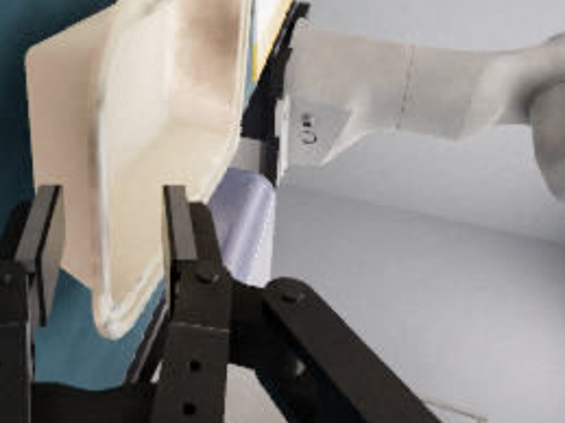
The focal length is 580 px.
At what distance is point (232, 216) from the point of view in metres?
0.642

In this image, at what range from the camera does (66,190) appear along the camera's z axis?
187 millimetres

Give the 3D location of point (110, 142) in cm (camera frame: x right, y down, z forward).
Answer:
(-8.0, -3.1, 25.6)

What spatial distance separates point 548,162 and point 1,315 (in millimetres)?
659

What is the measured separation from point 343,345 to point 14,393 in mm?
65

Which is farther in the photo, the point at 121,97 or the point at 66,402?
the point at 121,97

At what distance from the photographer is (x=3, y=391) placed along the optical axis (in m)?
0.099

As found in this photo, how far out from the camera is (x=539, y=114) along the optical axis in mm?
723

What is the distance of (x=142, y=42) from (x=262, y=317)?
0.578 feet

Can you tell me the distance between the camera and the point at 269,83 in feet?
2.342

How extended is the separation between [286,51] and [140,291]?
52.4 centimetres

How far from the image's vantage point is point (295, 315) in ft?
0.440

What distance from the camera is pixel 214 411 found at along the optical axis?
0.105 m

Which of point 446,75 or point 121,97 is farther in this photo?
point 446,75

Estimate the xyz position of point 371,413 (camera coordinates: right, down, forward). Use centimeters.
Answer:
(1.4, 3.4, 11.8)

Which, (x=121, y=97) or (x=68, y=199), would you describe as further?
(x=121, y=97)

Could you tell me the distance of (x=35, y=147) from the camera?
7.33 inches

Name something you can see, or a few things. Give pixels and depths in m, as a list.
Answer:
- food tray [116,92]: 0.250 m
